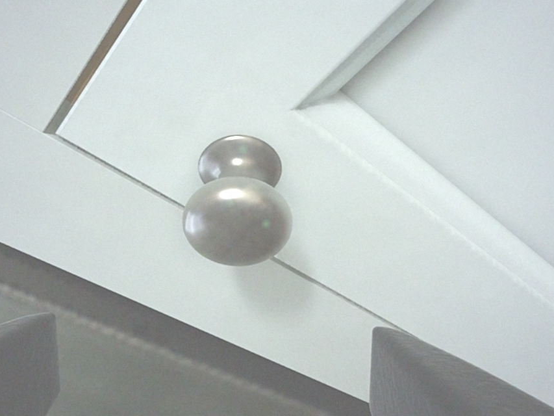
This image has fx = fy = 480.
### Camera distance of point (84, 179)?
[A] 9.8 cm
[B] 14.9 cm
B

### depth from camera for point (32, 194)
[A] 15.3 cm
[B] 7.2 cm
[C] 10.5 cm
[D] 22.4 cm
A

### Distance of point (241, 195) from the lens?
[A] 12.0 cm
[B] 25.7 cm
A

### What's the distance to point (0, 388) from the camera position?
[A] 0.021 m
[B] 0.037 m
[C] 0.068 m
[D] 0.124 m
C

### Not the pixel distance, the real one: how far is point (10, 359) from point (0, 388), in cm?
0.4 cm

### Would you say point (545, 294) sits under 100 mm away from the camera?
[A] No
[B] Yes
A

